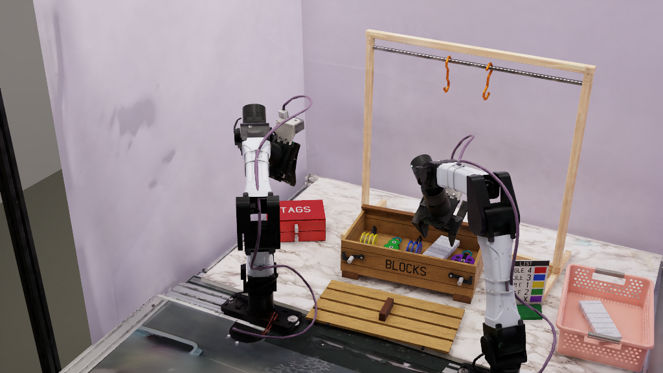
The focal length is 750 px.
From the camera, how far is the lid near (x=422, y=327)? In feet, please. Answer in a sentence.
It's roughly 6 ft from the lens.
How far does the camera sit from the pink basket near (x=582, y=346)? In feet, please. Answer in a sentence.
It's 6 ft away.
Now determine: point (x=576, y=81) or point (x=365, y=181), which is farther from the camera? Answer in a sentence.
The farther one is point (x=365, y=181).
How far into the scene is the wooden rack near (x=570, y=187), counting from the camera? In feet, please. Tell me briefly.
Maybe 6 ft.
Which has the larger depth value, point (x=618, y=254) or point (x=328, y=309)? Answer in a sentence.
That would be point (x=618, y=254).
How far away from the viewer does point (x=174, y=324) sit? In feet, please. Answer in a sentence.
That's 6 ft.
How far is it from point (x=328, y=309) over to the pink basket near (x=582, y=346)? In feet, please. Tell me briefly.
Around 2 ft.
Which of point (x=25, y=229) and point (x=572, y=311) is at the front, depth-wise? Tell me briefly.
Point (x=25, y=229).
